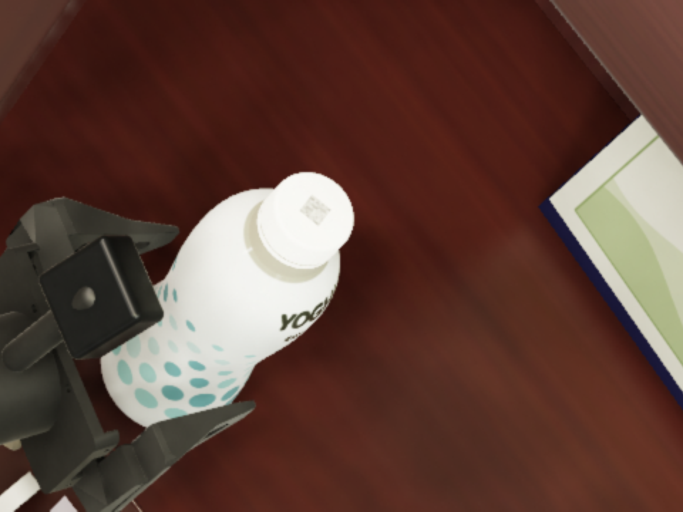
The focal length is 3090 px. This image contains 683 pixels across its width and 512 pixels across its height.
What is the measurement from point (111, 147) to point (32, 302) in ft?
0.679

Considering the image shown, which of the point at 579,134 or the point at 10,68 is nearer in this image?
the point at 10,68

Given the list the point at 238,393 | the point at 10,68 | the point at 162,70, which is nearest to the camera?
the point at 10,68

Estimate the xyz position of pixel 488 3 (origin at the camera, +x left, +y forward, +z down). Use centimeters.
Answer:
(-8.2, 171.1, -14.0)

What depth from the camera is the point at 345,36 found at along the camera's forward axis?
5.462ft

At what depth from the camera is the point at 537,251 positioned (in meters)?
1.659

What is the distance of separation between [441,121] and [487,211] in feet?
0.182

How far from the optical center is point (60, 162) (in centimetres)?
156.7

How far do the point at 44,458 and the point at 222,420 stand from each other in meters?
0.083

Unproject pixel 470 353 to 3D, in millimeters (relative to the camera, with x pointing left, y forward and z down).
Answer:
(-67, 1617, 51)

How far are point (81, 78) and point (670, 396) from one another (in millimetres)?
358

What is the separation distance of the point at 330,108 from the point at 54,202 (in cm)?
26.8

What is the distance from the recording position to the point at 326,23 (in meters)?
1.663

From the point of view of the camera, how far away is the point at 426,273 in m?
1.626

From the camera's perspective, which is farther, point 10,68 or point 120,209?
point 120,209

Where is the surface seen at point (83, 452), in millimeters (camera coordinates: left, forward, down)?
(116, 1383, 88)

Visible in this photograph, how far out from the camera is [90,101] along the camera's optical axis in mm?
1587

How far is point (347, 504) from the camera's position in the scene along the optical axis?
155.4cm

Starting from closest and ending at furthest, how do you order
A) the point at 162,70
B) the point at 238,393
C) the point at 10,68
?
the point at 10,68
the point at 238,393
the point at 162,70

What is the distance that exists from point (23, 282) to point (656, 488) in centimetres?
40.5

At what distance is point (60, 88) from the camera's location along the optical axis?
1.584m

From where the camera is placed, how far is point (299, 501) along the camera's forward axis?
60.81 inches

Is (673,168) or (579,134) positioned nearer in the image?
(673,168)
